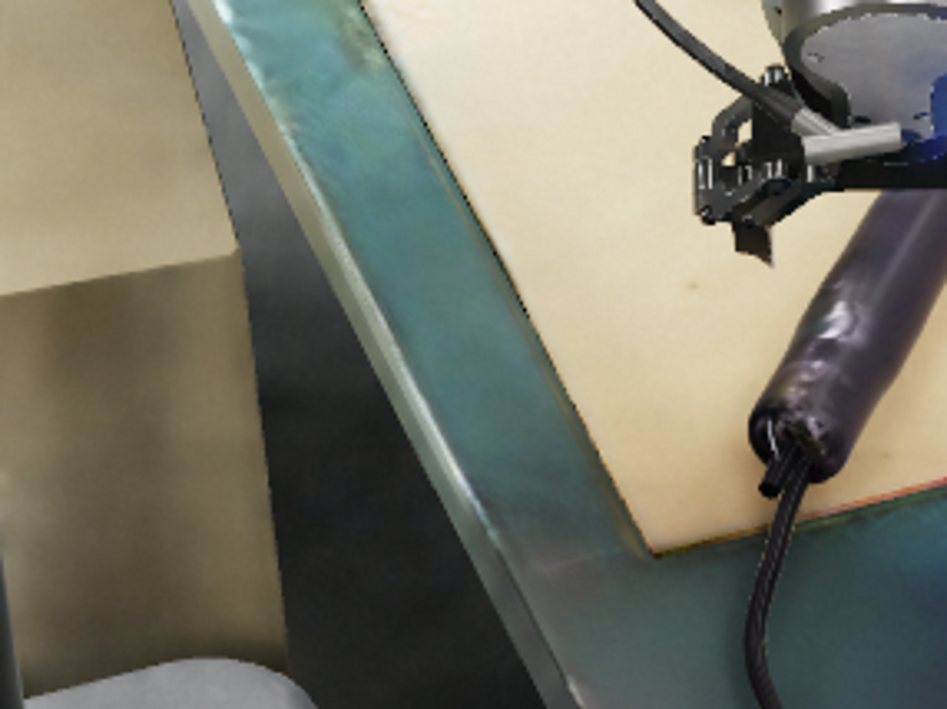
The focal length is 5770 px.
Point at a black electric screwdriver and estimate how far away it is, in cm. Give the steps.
Position in the image: (925, 243)
Edges: (814, 295), (913, 348)
Size in pixels = √((913 − 814)² + (348 − 295)²) = 112 px
Real size ≈ 3.9 cm
Distance from the camera = focal length × real size / size in pixels = 5770 × 3.9 / 112 = 200.9 cm
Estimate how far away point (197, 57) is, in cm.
351.0
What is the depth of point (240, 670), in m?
2.67
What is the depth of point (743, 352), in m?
2.03
